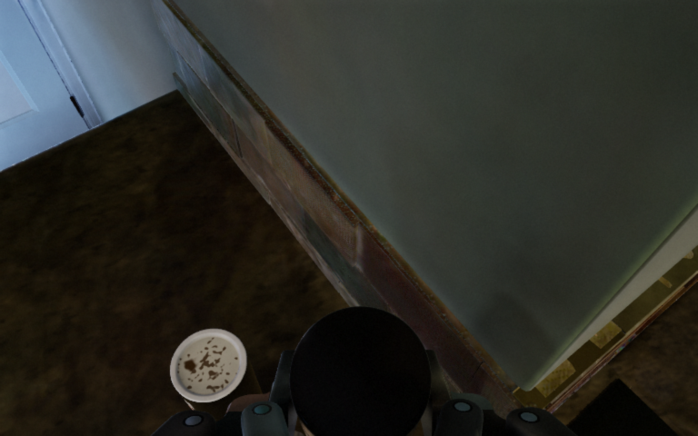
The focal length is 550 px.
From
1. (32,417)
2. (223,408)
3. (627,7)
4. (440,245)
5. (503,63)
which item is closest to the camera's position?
(627,7)

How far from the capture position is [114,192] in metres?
0.463

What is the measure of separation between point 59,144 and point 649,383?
0.610m

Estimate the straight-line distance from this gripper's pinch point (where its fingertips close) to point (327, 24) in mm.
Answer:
146

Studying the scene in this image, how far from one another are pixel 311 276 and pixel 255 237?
0.190 feet

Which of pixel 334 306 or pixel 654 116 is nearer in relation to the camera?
pixel 654 116

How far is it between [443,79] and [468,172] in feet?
0.118

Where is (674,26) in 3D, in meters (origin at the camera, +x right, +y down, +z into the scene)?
(0.067, -0.040, 0.113)

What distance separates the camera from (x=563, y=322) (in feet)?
0.651

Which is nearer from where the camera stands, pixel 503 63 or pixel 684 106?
pixel 684 106

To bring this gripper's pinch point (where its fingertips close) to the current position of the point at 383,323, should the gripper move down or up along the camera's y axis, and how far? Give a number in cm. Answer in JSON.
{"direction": "up", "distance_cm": 2.5}

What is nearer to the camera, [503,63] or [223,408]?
[503,63]

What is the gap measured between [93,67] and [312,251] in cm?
102.5

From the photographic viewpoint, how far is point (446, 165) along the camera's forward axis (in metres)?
0.212

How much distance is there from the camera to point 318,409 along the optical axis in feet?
0.533

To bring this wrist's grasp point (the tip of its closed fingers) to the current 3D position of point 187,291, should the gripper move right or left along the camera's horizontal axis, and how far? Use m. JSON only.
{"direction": "left", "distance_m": 0.125}

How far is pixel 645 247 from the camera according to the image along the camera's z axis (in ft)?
0.487

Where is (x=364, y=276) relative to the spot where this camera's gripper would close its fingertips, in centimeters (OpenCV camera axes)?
(0.6, -2.2, 13.8)

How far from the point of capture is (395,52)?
0.202 m

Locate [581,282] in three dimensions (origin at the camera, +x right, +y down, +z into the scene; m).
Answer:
(0.076, 0.021, 0.179)

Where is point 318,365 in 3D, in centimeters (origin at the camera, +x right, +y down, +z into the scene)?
(-0.9, 4.6, 16.9)

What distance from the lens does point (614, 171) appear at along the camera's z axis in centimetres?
14.4

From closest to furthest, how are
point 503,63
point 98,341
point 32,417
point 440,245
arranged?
point 503,63, point 440,245, point 32,417, point 98,341

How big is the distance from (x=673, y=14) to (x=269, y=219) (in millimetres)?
363

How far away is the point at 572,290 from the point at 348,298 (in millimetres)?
226

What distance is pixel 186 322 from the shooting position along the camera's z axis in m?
0.396

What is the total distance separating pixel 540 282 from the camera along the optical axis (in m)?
0.198
